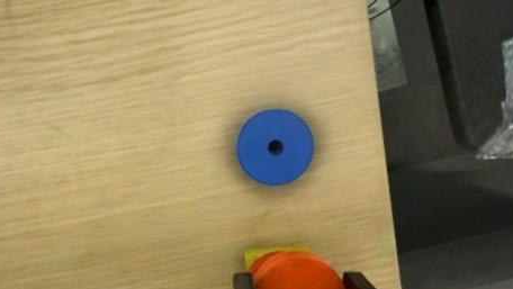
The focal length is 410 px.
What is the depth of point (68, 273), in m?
0.212
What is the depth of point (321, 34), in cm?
20.0
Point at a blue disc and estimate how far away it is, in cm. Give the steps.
Location: (258, 168)
Opposite edges: (275, 107), (275, 185)
Apparent size = 185 - 107 = 78 px
Physical size ≈ 3.7 cm
Depth = focal length · physical size / apparent size = 410 · 3.7 / 78 = 19.4 cm
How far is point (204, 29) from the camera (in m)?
0.197
